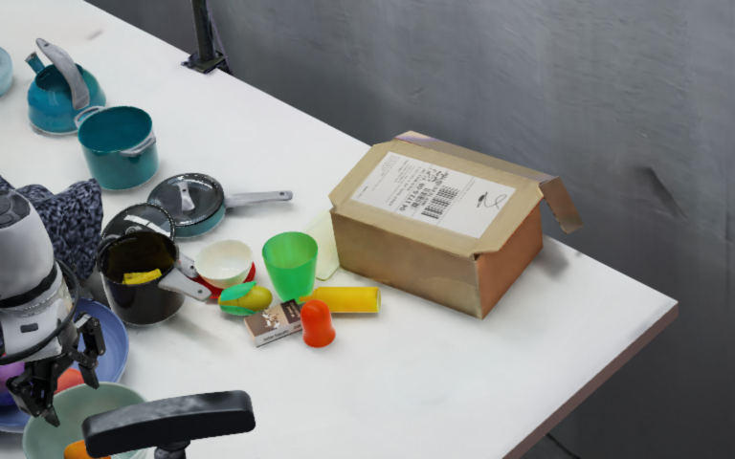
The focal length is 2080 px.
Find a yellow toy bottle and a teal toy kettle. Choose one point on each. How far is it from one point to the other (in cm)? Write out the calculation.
Yellow toy bottle: at (336, 299), depth: about 282.0 cm
Teal toy kettle: at (54, 111), depth: about 319.0 cm
Gap in the image plane: about 51.9 cm
Depth gap = 319.0 - 282.0 = 37.0 cm
Straight-line distance = sqrt(gap in the image plane^2 + depth gap^2) = sqrt(51.9^2 + 37.0^2) = 63.7 cm
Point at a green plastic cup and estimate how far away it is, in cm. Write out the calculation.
Pixel: (284, 257)
Opposite edges: (266, 267), (316, 267)
Apparent span = 316 - 266 = 50 px
Real span: about 6.9 cm
Distance = focal length * real span / apparent span = 2080 * 6.9 / 50 = 287.0 cm
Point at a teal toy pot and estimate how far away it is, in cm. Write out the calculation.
Pixel: (106, 132)
Opposite edges: (109, 107), (129, 189)
Apparent span = sqrt((129 - 109)^2 + (189 - 107)^2) = 84 px
Real span: about 13.4 cm
Distance = focal length * real span / apparent span = 2080 * 13.4 / 84 = 331.8 cm
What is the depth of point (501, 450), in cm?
261.7
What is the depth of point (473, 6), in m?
3.154
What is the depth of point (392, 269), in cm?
284.0
